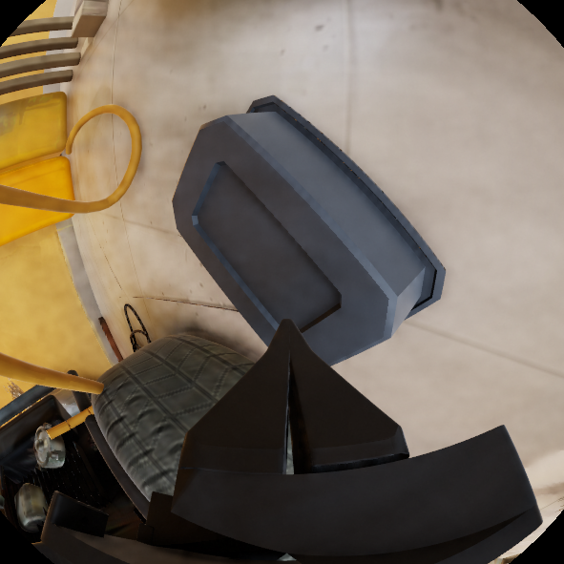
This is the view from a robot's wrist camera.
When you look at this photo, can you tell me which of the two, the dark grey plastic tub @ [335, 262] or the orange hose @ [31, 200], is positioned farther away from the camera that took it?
The orange hose

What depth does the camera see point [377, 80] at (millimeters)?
105 mm

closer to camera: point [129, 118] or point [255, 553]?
Point [255, 553]

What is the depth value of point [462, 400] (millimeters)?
151 mm

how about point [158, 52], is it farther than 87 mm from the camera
Yes

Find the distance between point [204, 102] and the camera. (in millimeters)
179 mm

